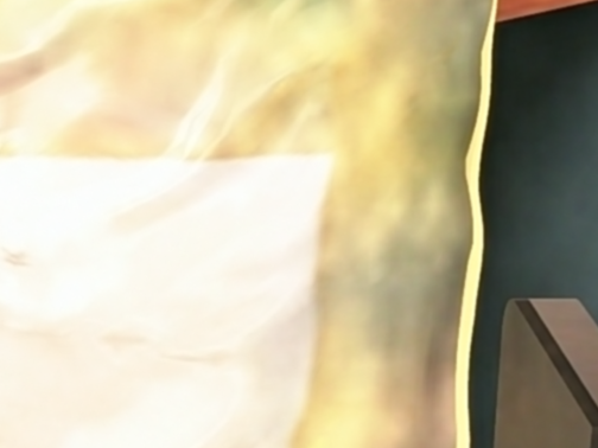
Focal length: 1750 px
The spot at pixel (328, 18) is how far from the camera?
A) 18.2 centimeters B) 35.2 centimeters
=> A
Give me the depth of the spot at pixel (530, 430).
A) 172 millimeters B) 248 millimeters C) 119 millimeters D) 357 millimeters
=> A
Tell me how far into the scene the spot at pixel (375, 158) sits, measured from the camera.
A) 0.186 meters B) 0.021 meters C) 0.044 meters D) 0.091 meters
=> A
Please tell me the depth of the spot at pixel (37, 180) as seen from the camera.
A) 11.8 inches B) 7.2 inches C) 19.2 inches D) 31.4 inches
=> B
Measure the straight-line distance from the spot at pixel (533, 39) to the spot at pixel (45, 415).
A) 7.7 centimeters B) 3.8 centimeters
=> A
